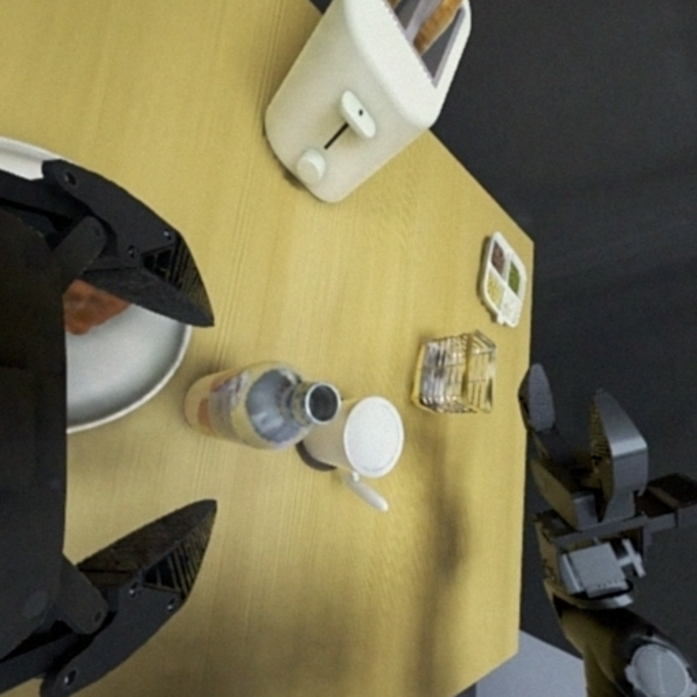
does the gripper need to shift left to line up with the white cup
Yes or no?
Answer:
No
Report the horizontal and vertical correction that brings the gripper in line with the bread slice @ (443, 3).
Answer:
15.1 centimeters right; 35.9 centimeters up
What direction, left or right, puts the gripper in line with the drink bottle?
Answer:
Right
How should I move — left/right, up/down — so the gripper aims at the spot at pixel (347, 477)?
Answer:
5.5 centimeters right; 8.7 centimeters down
